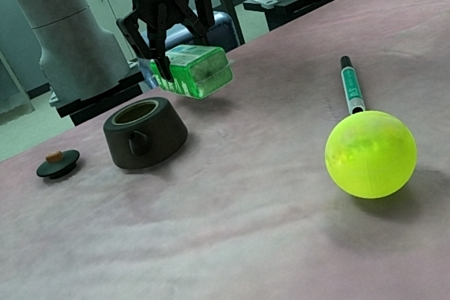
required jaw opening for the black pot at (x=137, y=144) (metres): 0.092
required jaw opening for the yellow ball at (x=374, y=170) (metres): 0.064
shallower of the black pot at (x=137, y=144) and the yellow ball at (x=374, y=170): yellow ball
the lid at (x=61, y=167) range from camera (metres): 0.556
